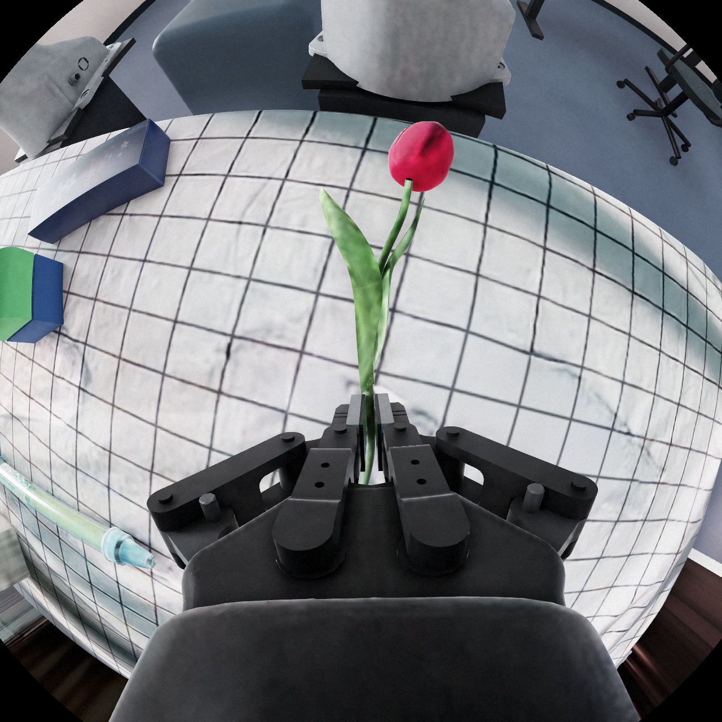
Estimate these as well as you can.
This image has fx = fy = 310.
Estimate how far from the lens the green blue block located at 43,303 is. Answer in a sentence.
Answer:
The green blue block located at 43,303 sits about 16.7 cm away.
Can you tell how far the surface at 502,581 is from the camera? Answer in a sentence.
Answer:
I'd say 4.5 cm.
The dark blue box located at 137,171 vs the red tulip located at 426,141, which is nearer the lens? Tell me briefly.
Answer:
the red tulip
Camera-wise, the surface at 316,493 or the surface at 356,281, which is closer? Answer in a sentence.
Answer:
The surface at 316,493 is closer.
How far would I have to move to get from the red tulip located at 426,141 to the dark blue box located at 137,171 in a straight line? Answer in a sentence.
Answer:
They're about 20.4 cm apart.
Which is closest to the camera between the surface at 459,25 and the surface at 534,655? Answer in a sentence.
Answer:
The surface at 534,655 sits closer.
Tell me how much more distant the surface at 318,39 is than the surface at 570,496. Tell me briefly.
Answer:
Looks like 11.9 cm.
